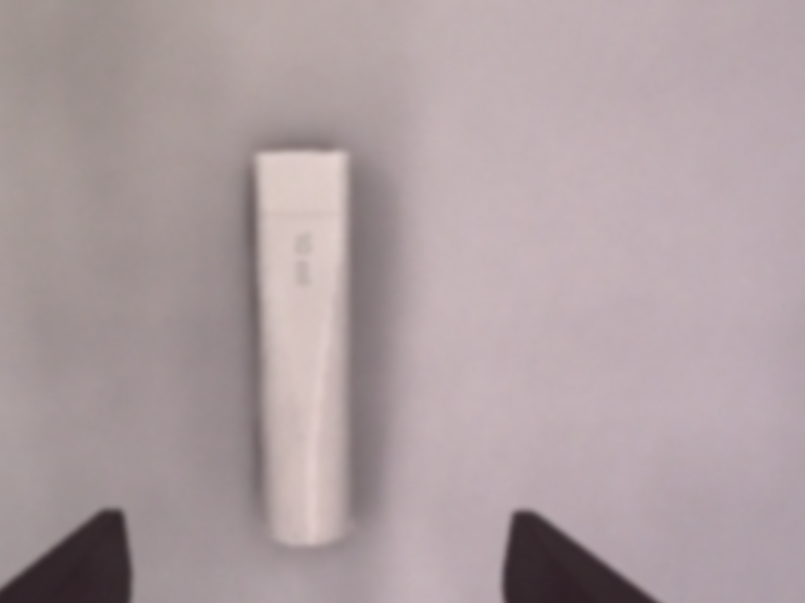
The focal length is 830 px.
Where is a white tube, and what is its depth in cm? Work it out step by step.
Pixel: (306, 193)
Opposite edges: (301, 153), (301, 438)
Size in pixels = 438 − 153 = 285 px
Real size ≈ 6.1 cm
Depth = focal length × real size ÷ size in pixels = 830 × 6.1 ÷ 285 = 17.8 cm
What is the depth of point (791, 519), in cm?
21.4
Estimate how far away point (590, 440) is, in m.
0.21
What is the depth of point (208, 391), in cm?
20.3
